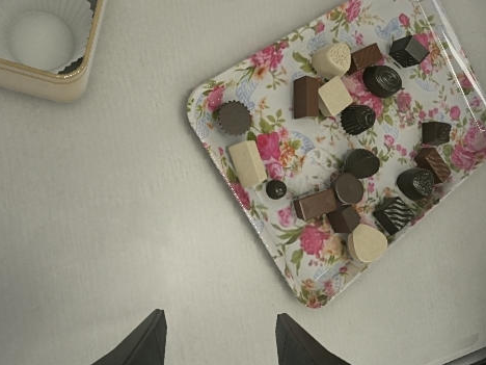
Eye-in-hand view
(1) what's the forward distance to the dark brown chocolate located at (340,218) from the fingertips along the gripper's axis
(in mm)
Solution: Estimated 166 millimeters.
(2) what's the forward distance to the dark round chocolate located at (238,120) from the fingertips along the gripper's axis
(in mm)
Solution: Estimated 198 millimeters.
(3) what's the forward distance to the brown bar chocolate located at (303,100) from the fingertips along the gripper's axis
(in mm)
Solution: Estimated 224 millimeters.
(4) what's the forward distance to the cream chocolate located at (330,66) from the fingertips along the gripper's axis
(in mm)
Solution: Estimated 250 millimeters.
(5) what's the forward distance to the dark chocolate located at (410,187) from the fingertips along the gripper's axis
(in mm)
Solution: Estimated 204 millimeters.
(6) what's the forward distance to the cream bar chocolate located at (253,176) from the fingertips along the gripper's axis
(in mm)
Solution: Estimated 167 millimeters.
